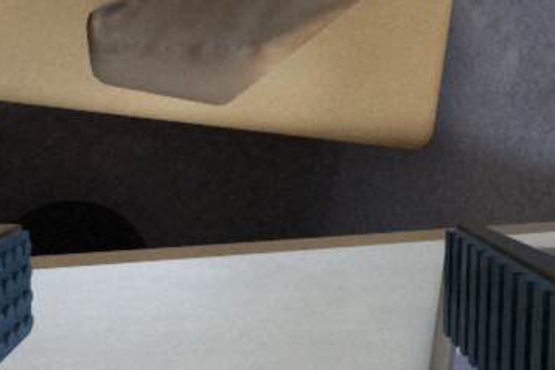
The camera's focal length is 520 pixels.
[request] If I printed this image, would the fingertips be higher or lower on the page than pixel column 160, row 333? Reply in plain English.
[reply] The fingertips are higher in the image.
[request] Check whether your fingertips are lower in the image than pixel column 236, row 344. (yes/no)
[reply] No.
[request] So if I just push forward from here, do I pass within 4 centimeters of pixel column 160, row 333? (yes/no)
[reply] no
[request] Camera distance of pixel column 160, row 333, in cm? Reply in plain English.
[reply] Pixel column 160, row 333 has a depth from the camera of 29.3 centimeters.
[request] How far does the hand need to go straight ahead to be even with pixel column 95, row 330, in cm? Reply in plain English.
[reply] The approach depth from the fingertips to pixel column 95, row 330 is about 15.6 centimeters.
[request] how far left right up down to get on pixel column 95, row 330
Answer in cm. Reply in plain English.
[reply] The alignment correction needed for pixel column 95, row 330 in the end effector's frame is 8.4 centimeters to the left and 8.4 centimeters down.
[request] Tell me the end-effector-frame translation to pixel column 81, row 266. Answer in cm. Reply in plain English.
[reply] For the tool tip to get to pixel column 81, row 266, move it 9.0 centimeters to the left, 4.8 centimeters down and 15.4 centimeters forward.
